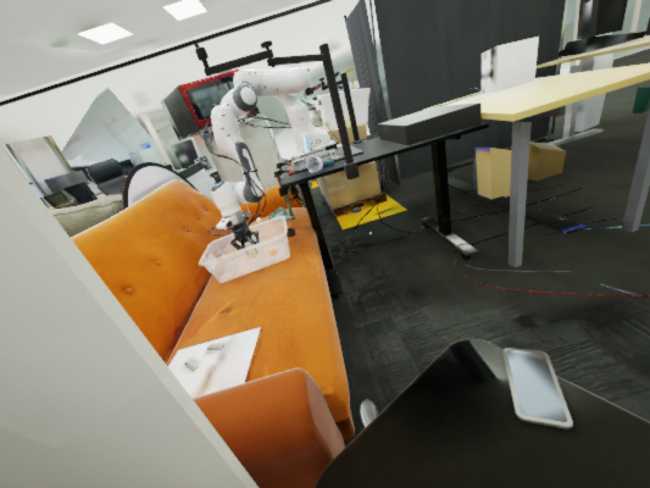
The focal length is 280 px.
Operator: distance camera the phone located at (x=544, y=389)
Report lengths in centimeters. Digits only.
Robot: 49.0
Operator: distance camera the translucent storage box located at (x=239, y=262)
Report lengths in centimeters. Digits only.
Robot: 118.6
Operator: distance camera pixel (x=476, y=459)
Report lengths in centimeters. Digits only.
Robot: 43.6
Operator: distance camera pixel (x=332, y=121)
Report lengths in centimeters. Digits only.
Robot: 240.0
